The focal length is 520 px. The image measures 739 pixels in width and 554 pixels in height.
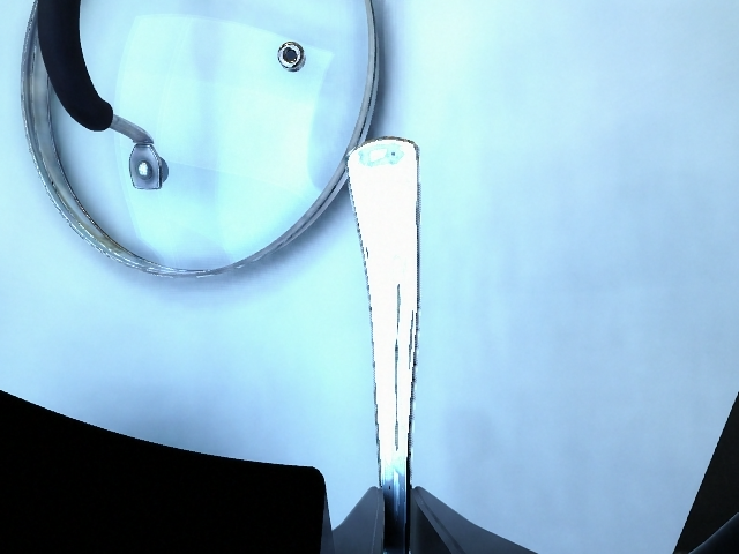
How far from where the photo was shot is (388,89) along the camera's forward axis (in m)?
0.199

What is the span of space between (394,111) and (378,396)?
4.79 inches

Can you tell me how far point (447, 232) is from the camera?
194 millimetres

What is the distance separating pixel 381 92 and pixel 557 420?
5.42 inches

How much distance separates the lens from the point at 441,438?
19.7 centimetres

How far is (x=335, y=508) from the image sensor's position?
21.1cm

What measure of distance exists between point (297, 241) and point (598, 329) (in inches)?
4.65

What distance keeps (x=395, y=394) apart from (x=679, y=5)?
0.159 meters

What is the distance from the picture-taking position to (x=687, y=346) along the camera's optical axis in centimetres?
17.1

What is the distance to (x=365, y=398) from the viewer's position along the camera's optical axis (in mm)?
205

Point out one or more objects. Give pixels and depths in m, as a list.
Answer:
- silver spoon (393, 238): 0.117 m

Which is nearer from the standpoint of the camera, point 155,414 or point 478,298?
point 478,298

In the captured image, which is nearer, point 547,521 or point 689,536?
point 547,521

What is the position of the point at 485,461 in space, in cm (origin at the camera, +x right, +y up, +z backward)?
(4.3, -6.8, -19.2)

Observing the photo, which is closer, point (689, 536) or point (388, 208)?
point (388, 208)

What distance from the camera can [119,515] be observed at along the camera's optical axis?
0.063ft

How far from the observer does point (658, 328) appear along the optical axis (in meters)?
0.174

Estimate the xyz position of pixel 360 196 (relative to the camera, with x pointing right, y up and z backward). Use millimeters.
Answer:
(-2, 18, -119)
